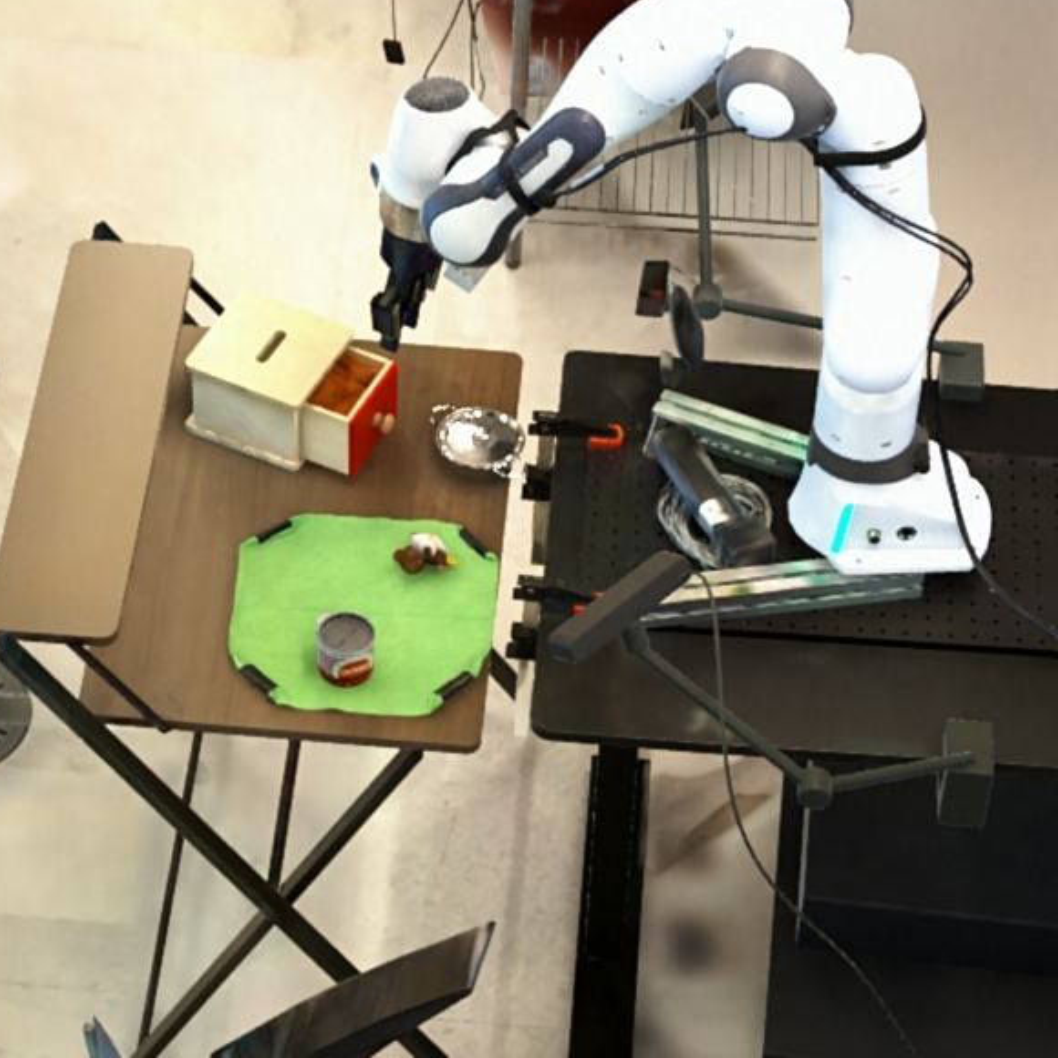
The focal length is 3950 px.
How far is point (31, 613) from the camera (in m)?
4.283
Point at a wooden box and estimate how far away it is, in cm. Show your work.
Position in the image: (258, 349)
Endpoints: (193, 350), (391, 425)
Apparent span = √((391 - 193)² + (425 - 350)²) = 212 px
True span ≈ 24.6 cm
Depth = focal length × true span / apparent span = 3950 × 24.6 / 212 = 458.3 cm
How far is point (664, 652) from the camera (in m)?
4.352
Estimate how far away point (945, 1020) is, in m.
4.772
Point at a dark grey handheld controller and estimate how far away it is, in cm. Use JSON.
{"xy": [734, 548], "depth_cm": 436.3}
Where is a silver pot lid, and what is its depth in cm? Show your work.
Position in the image: (482, 436)
Endpoints: (441, 439), (524, 439)
Apparent span = 524 - 441 = 83 px
True span ≈ 9.8 cm
Depth = focal length × true span / apparent span = 3950 × 9.8 / 83 = 466.4 cm
